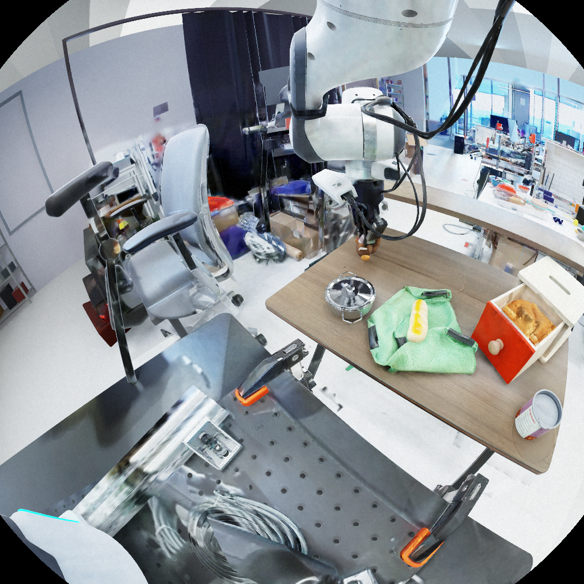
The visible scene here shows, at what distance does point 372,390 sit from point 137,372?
0.977 meters

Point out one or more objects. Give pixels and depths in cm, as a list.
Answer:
- green cloth [404,353]: 36.0 cm
- silver pot lid [351,292]: 47.3 cm
- tin can [544,402]: 21.0 cm
- wooden box [510,360]: 27.7 cm
- bread roll [420,320]: 38.6 cm

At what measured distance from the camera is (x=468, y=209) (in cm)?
48.8

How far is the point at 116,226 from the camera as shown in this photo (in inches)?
64.73

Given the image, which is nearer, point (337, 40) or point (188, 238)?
point (337, 40)

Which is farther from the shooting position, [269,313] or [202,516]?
[269,313]

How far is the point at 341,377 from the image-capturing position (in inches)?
44.17

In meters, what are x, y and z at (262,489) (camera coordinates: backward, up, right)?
(-0.205, -0.203, -0.031)

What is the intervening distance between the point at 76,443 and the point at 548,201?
8.048 ft

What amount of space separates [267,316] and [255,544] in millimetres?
1370

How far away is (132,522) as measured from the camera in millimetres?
164

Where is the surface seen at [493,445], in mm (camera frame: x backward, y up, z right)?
(-232, -218, 288)

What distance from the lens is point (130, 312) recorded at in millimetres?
1282

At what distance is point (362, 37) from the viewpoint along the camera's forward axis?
0.367 ft

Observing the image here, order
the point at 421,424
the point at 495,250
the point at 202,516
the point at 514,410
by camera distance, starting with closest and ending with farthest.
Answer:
the point at 202,516 → the point at 514,410 → the point at 421,424 → the point at 495,250

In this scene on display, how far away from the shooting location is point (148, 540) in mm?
149

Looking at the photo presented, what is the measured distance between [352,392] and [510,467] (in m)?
0.845

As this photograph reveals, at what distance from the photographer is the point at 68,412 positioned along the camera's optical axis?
1071 mm
